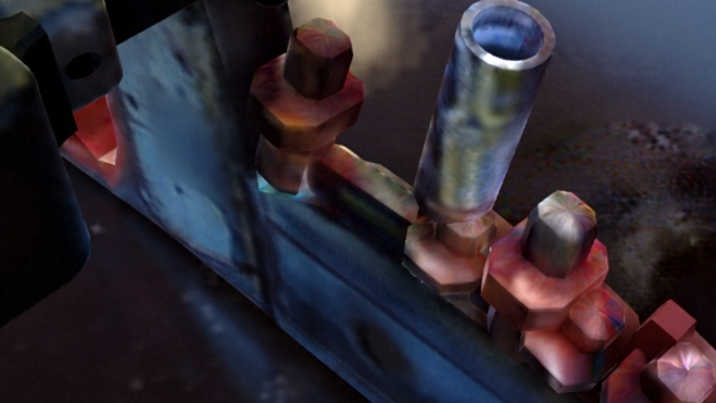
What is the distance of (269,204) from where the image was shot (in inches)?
7.57

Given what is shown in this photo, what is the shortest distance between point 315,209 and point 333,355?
0.035 meters

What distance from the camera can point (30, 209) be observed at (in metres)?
0.118

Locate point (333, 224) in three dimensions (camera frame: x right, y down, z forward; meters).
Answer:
(-0.004, 0.004, 0.179)

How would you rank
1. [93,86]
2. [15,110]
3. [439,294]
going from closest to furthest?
[15,110] < [93,86] < [439,294]

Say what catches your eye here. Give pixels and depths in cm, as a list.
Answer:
- silver socket (463,173): 14.8 cm

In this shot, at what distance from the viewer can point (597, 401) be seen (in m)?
0.152

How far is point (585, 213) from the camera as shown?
14.1cm

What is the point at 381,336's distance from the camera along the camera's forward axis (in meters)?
0.186

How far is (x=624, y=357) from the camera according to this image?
0.476 ft

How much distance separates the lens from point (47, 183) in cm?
11.8

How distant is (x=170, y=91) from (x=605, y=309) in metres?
0.085

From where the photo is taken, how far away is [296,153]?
17.6 cm

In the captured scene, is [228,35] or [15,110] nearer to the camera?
[15,110]

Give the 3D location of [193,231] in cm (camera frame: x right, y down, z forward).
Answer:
(-3.2, 0.6, 22.2)

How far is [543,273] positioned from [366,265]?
0.134 ft

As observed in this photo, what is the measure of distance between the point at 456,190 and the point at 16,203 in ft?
0.193
